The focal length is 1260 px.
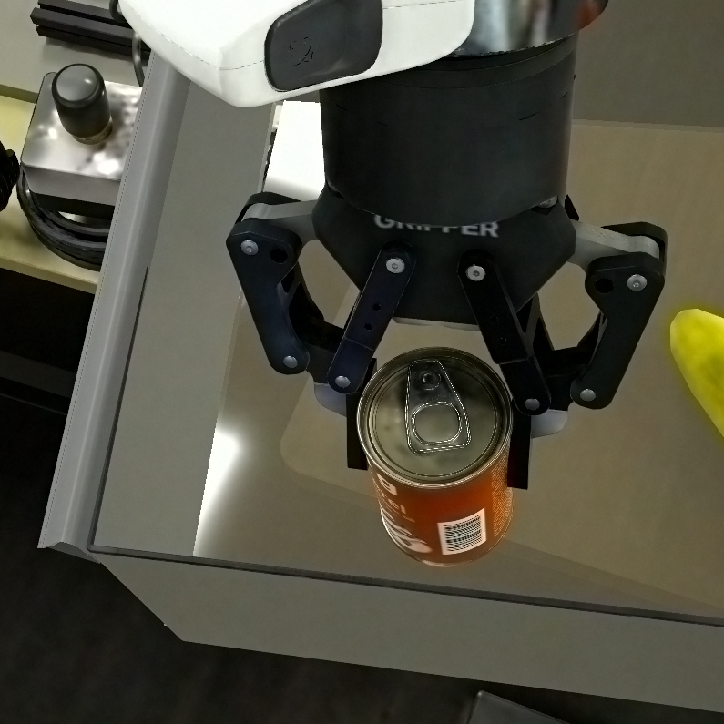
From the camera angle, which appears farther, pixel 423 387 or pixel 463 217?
pixel 423 387

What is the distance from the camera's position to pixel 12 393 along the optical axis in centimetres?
164.5

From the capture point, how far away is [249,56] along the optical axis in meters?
0.294

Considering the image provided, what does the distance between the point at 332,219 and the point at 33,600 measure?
1352 millimetres

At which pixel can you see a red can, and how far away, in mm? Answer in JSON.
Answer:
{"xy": [403, 427], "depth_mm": 437}

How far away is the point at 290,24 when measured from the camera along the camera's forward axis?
294 mm

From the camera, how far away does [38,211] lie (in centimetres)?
89.6

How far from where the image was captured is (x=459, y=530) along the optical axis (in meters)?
0.462

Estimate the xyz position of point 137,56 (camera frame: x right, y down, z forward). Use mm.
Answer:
(-161, -220, 908)

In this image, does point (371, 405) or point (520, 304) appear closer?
point (520, 304)

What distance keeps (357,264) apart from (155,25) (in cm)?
11.8

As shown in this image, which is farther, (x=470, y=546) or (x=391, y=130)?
(x=470, y=546)

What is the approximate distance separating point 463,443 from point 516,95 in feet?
0.438

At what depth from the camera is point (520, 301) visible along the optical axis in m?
0.403

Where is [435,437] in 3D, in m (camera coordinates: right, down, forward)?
(0.025, 0.026, 0.434)

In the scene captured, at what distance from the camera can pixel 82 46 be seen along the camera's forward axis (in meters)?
0.976

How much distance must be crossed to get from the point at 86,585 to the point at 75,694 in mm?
142

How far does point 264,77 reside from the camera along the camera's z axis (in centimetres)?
30.0
